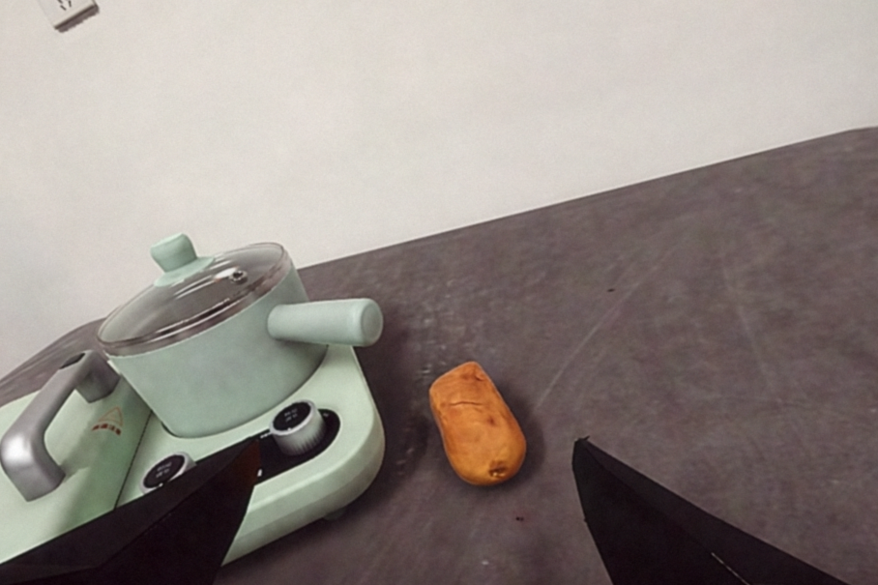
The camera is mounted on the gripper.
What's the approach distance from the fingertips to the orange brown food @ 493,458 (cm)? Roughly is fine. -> 12 cm forward.
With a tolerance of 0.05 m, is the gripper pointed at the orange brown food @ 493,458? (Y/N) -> N
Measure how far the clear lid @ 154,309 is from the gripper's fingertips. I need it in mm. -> Roughly 262 mm.
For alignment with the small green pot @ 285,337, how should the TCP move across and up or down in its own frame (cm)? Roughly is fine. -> Go 9 cm left and 4 cm down.
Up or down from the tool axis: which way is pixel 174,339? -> It's down in the gripper's frame.
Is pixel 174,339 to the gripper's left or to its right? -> Pixel 174,339? left.
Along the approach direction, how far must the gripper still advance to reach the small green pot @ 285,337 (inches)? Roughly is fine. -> It's 8 in.
